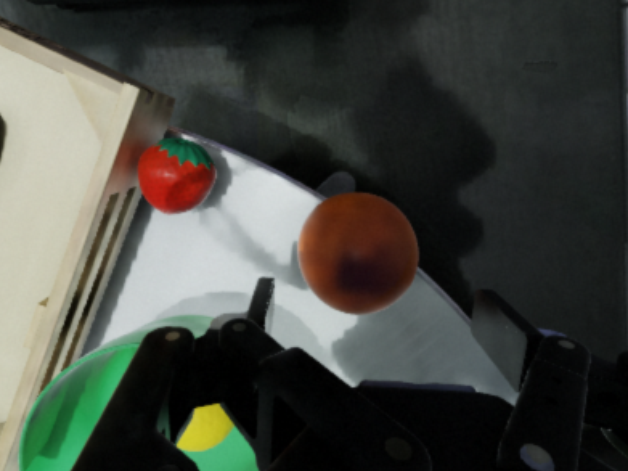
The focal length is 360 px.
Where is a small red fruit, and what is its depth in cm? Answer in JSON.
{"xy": [167, 185], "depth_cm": 20.4}
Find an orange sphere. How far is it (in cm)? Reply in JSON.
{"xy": [376, 253], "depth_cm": 18.0}
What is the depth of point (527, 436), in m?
0.071
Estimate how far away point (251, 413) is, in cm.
10.5
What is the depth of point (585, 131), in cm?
94.0
